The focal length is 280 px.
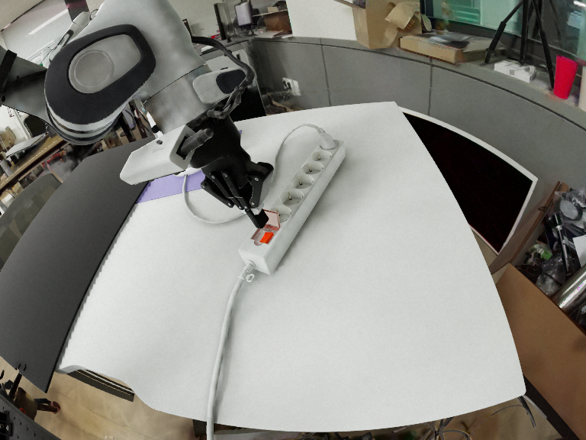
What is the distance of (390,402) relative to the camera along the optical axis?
24.3cm

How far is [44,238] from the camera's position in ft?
1.977

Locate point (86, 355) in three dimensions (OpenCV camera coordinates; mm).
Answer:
(-350, 230, 335)

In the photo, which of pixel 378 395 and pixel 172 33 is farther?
pixel 378 395

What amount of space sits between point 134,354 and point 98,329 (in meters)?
0.108

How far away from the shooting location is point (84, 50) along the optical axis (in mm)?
156

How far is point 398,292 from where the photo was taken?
33.9 cm

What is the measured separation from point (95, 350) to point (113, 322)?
60 millimetres

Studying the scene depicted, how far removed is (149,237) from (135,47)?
1.334ft

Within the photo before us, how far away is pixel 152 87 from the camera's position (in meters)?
0.235

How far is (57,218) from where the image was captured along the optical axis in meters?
0.662

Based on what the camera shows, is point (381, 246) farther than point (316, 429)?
Yes

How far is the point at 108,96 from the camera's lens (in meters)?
0.187

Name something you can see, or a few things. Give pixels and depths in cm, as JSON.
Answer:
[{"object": "kettle cord", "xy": [233, 218], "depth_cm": 49.6}, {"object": "power cable", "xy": [219, 362], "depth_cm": 29.9}, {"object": "white power strip", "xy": [281, 226], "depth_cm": 40.8}]

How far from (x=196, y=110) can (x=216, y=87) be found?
32 millimetres

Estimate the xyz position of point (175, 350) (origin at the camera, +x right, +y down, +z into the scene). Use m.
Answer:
(-0.166, 0.183, 0.333)

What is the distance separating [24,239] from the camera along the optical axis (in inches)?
25.25

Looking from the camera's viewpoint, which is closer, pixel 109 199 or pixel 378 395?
pixel 378 395
